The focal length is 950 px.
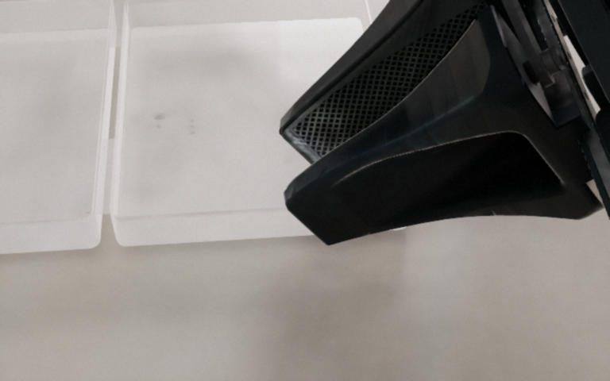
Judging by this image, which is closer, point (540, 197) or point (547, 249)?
point (540, 197)

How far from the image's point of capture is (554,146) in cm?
20.8

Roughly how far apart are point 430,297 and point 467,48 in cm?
8.1

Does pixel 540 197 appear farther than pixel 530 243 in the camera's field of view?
No

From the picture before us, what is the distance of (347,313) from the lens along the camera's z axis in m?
0.260

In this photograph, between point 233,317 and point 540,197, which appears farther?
point 233,317

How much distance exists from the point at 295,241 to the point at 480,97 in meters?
0.094

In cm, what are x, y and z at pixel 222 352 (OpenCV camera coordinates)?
(-2.2, 4.3, 25.1)

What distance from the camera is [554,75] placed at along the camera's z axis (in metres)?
0.212

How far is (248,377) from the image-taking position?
246mm

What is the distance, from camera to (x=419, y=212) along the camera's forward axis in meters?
0.245

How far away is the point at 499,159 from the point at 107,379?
114 millimetres

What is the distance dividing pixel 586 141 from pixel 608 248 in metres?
0.083

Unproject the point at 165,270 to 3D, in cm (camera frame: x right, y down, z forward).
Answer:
(-4.0, 2.3, 27.0)

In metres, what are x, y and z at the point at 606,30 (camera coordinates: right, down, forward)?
(0.060, -0.032, 0.191)

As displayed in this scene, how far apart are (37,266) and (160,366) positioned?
0.167 ft

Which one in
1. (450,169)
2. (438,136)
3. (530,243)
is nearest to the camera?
(438,136)

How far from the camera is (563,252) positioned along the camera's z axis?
0.276 metres

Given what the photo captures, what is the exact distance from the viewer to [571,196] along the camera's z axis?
8.73 inches

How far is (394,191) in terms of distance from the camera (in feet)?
0.792

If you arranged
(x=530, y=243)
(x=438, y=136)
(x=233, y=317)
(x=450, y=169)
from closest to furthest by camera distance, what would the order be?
(x=438, y=136) → (x=450, y=169) → (x=233, y=317) → (x=530, y=243)

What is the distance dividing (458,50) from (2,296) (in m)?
0.142

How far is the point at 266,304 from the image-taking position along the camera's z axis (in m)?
0.262
